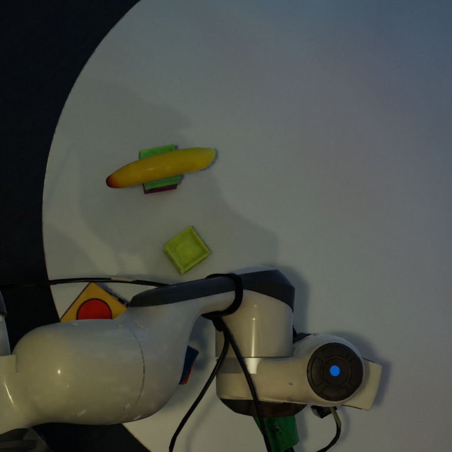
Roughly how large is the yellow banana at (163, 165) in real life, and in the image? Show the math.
Actual size ≈ 17.3 cm
Edge pixels: (106, 179), (215, 153)
Apparent size = √((215 - 106)² + (179 - 153)²) = 112 px
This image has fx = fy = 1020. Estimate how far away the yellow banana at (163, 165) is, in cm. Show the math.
Distance from the camera = focal length · actual size / apparent size = 1020 · 17.3 / 112 = 157.6 cm
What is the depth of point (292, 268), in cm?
168.1
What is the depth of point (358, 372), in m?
1.206
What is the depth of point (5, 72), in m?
2.433
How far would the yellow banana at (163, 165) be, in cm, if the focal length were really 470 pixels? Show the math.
Distance from the camera = focal length · actual size / apparent size = 470 · 17.3 / 112 = 72.6 cm
